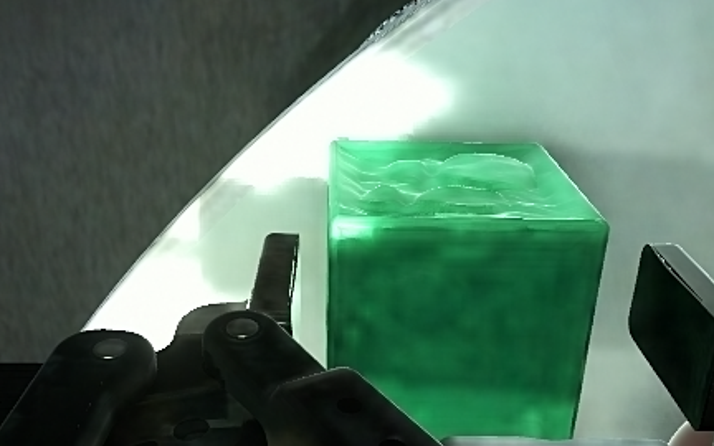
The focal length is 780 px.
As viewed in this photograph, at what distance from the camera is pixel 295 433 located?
93mm

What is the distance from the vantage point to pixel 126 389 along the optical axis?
0.104m

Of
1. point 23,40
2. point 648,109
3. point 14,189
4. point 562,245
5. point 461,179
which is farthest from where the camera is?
point 14,189

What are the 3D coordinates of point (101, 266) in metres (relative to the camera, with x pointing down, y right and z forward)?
(0.078, -0.452, 1.370)

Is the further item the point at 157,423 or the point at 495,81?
the point at 495,81

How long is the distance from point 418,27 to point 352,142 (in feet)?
0.104

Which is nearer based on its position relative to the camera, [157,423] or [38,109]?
[157,423]

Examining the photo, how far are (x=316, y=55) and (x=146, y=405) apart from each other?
3.844 ft

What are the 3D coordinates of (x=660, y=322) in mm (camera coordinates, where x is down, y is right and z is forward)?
(20, 60, 152)

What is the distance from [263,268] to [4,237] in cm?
134.1

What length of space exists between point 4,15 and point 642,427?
122.0 centimetres

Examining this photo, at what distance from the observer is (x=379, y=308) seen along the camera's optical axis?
15.5 cm

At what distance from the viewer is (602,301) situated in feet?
0.708

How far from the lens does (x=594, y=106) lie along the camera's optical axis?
19.5 cm

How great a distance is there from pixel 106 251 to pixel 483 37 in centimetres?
126.6

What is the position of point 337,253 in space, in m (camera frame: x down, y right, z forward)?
(0.006, -0.004, 0.148)

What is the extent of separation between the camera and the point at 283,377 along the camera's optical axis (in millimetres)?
104

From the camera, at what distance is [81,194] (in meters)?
1.318

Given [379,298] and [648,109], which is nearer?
[379,298]

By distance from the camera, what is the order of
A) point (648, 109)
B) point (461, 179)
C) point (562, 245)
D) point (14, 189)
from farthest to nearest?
point (14, 189) → point (648, 109) → point (461, 179) → point (562, 245)

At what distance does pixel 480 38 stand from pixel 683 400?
9.5 centimetres

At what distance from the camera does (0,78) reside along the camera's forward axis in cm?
124.2

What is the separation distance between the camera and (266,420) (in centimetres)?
10.0
